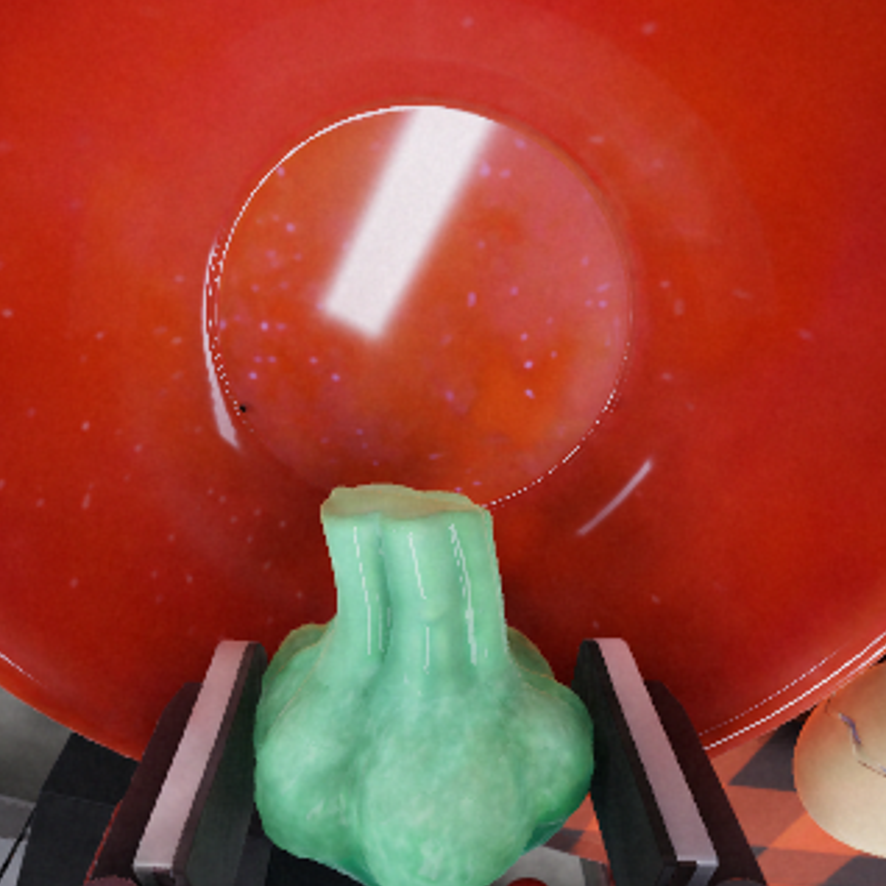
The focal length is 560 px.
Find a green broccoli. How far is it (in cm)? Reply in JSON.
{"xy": [458, 731], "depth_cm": 7.5}
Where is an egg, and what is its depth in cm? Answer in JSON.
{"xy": [859, 823], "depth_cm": 15.6}
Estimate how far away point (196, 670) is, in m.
0.116
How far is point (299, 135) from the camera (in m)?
0.098
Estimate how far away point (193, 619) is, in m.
0.120
